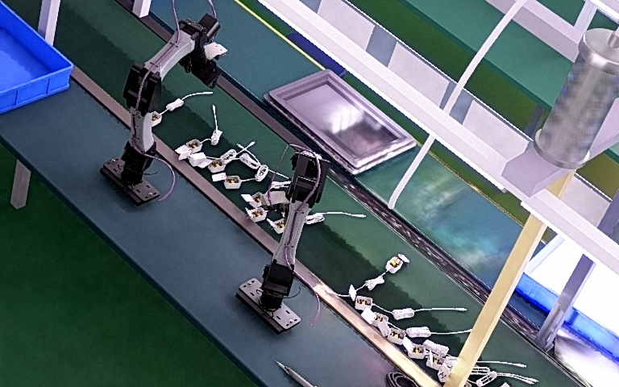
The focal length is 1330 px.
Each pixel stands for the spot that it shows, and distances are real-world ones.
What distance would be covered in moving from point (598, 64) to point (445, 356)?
4.504 ft

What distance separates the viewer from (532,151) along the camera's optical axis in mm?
3027

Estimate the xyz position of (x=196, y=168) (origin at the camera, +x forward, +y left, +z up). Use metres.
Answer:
(4.295, 0.366, 0.082)

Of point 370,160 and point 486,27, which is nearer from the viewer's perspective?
point 370,160

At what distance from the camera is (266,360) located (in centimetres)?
376.0

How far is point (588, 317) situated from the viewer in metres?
4.102

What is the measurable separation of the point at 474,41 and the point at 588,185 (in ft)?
5.346

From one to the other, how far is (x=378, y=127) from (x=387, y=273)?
69.6 centimetres

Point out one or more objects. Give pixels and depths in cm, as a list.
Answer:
- tray (329, 93): 474.0 cm
- white adapter (370, 315): 395.2 cm

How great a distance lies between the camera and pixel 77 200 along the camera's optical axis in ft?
13.263

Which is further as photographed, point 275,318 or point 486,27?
point 486,27

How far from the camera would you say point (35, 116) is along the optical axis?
427.9 centimetres

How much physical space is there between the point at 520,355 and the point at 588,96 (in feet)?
4.436

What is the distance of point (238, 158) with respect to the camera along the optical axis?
436.0 cm

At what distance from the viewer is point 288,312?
387.2 cm

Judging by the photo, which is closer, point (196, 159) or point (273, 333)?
point (273, 333)

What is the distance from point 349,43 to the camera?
10.604 ft

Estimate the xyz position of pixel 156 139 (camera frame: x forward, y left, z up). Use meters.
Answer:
(4.335, 0.498, 0.177)
